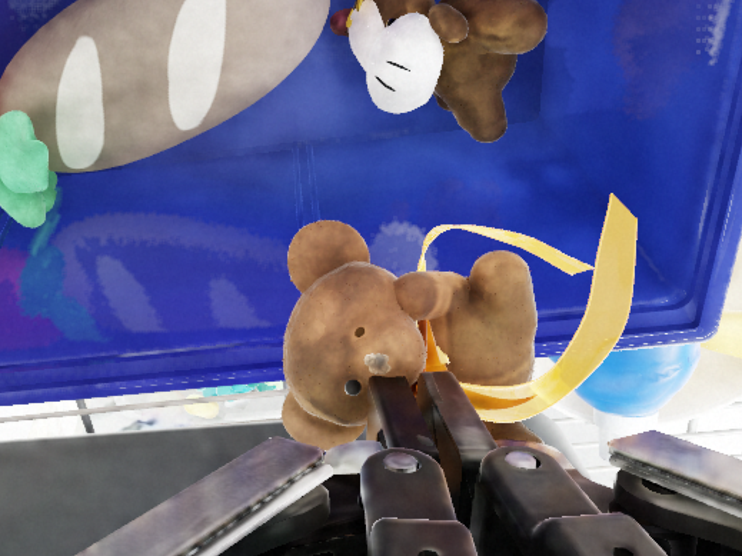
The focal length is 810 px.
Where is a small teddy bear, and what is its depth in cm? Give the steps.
Position in the image: (365, 335)
Opposite edges: (286, 328), (627, 317)
Apparent size = sqrt((627 - 286)**2 + (328 - 317)**2) = 341 px
Real size ~ 7.0 cm
Distance from the camera = focal length * real size / apparent size = 810 * 7.0 / 341 = 16.6 cm
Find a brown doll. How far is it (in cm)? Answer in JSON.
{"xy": [431, 49], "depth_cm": 26.9}
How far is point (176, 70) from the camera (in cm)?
27.3
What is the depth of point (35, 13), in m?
0.313
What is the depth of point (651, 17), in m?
0.232
